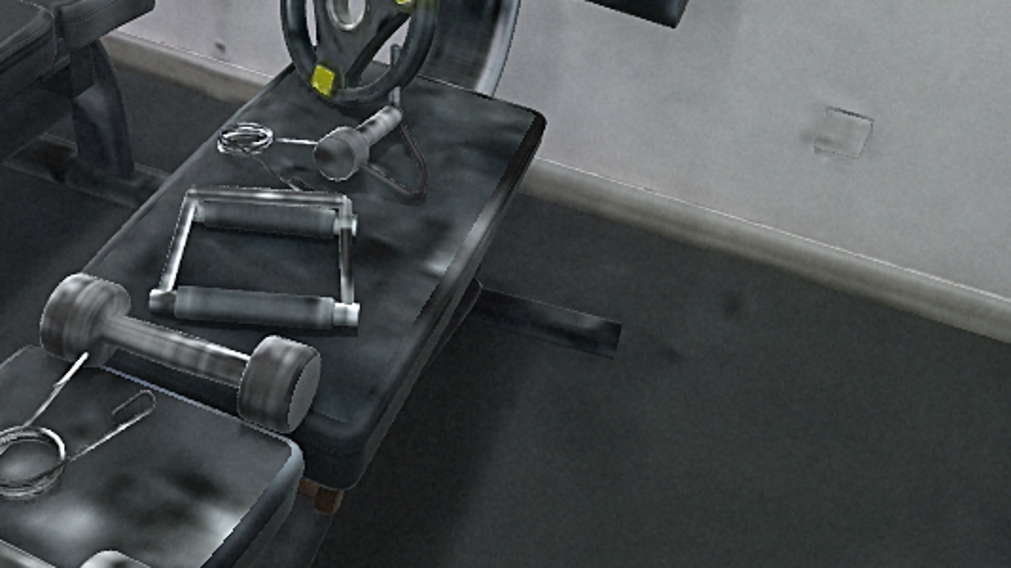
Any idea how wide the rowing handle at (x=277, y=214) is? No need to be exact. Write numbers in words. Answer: Seventeen centimetres
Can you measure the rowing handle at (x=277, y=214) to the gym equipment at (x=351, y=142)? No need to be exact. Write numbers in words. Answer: Thirteen centimetres
